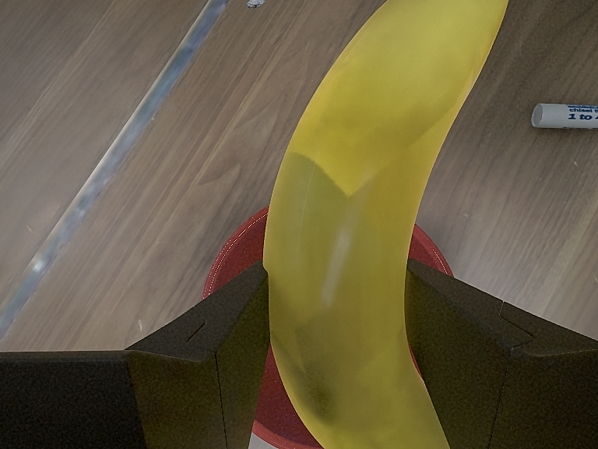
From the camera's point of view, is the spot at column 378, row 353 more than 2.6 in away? yes
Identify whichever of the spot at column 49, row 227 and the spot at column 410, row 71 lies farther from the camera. the spot at column 49, row 227
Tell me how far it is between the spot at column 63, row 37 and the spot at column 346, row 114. 15.6 in
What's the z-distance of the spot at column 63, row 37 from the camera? 14.3 in
